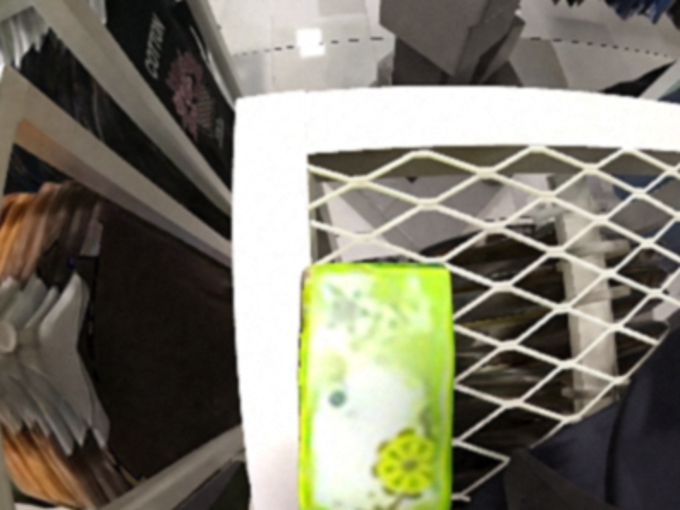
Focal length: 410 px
Going straight from the point at (208,509) to the white rack at (275,145) covers 5.7 in.
The distance from the camera to the white rack at (275,145) minus the distance to the green rectangular block at (373,309) comes out to 2.1 in.
The image puts the point at (589,383) at a depth of 8.0 in.
The scene depth at the point at (431,443) is 4.5 in.
The point at (443,380) lies at roughly 4.6 in from the camera.
Seen from the camera, the point at (31,242) lies further off than the point at (208,509) by about 12.6 in.
